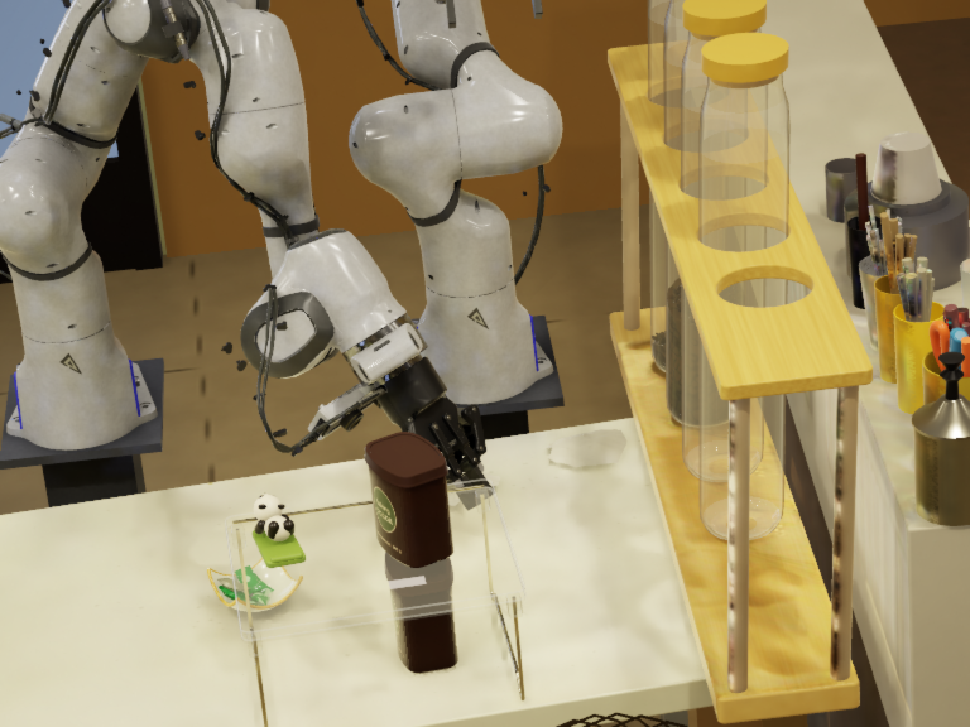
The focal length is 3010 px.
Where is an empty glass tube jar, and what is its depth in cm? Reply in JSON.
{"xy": [747, 114], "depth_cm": 307.5}
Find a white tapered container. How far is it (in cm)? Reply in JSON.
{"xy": [904, 169], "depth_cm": 337.7}
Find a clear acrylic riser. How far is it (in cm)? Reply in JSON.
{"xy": [335, 601], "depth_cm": 311.0}
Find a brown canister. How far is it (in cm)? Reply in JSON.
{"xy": [414, 543], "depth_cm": 313.9}
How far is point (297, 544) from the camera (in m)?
3.205
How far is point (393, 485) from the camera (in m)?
3.120
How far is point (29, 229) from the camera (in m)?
3.512
